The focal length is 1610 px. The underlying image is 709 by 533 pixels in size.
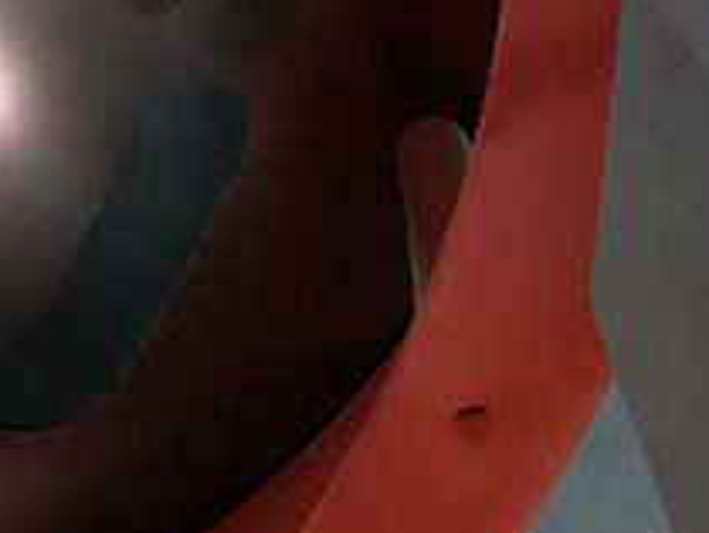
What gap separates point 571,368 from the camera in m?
0.103

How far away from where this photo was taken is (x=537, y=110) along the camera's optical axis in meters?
0.093

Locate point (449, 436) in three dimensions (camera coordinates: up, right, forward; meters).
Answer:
(-0.011, 0.006, 0.105)

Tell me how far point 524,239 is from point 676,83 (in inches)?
1.34

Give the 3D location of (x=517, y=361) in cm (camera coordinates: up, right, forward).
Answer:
(-0.6, 1.0, 10.2)

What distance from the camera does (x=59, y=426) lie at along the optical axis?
6.11 inches

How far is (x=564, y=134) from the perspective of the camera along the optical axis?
3.70 inches

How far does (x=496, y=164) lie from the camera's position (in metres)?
0.095

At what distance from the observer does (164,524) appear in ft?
0.537

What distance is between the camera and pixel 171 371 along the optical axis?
15.5 cm

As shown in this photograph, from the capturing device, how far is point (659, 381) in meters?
0.067

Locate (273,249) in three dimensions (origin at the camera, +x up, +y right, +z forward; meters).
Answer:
(0.002, -0.008, 0.149)

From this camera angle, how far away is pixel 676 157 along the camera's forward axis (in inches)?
2.53
